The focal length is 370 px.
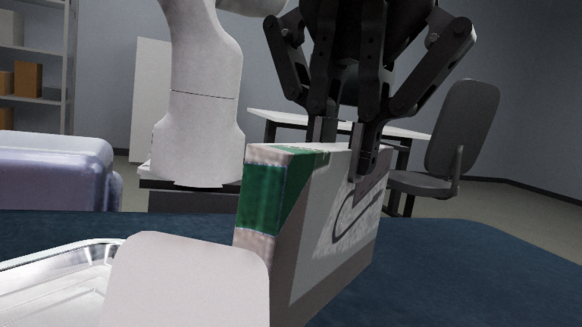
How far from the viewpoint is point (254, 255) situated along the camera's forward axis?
12.6cm

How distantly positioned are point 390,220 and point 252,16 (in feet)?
1.318

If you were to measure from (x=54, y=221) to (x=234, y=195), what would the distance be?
0.255 m

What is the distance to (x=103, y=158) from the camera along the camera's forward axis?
2.023 feet

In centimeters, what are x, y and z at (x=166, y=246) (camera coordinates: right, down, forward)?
(-4.3, 2.8, 12.8)

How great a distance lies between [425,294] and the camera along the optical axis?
356 mm

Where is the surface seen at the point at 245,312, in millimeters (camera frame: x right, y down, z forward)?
(-14, 47, 118)

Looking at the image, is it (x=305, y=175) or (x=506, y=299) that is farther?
(x=506, y=299)

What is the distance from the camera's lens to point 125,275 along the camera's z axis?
4.86 inches

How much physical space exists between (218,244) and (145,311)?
0.099 feet

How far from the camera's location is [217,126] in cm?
57.9

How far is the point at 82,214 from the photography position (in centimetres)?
42.3

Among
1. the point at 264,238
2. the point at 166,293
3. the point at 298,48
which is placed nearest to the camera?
the point at 166,293

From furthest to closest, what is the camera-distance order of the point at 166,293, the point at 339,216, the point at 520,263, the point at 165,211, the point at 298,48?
the point at 165,211
the point at 520,263
the point at 298,48
the point at 339,216
the point at 166,293

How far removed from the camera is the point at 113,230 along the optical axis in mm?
394

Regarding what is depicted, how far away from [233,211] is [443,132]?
5.690 feet

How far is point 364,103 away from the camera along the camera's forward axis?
0.715 feet

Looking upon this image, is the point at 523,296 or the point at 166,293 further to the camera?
the point at 523,296

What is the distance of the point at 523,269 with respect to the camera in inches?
18.10

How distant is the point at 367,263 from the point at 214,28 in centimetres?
40.3

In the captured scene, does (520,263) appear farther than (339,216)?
Yes

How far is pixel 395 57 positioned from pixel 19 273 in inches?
11.87

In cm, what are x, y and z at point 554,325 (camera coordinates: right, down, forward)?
(23.7, 14.5, 33.6)
